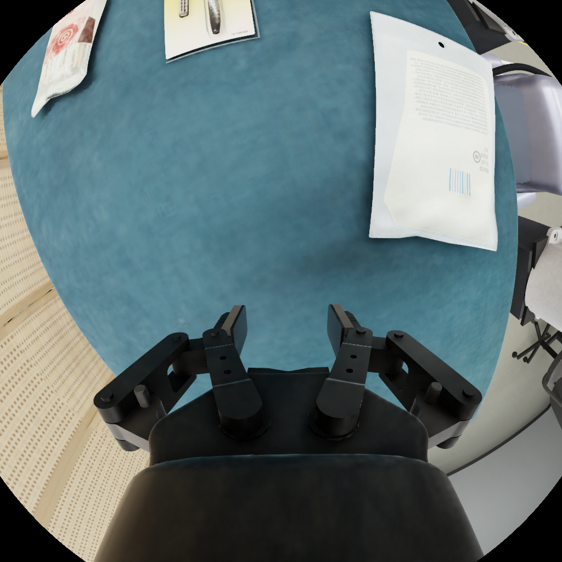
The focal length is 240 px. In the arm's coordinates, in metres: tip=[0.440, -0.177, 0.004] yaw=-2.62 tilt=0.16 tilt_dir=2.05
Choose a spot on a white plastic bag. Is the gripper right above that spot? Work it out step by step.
White plastic bag: at (419, 191)
Where the gripper would land: (287, 265)
Error right in the picture ~ 0.124 m
Error up in the picture ~ 0.085 m
Picture right, in the arm's axes = (cos(yaw), sin(yaw)) = (cos(-2.62), sin(-2.62)) = (-0.867, -0.498)
Picture up, in the arm's axes = (-sin(yaw), cos(yaw)) = (0.498, -0.867)
Move = error right * picture right + error up * picture up = 0.124 * (-0.867, -0.498) + 0.085 * (0.498, -0.867) = (-0.065, -0.135) m
New position = tip + move = (0.440, -0.177) + (-0.065, -0.135) = (0.375, -0.312) m
Length of the move = sqrt((-0.065)**2 + (-0.135)**2) = 0.150 m
Lined up (within 0.02 m)? 0.150 >= 0.02, so no
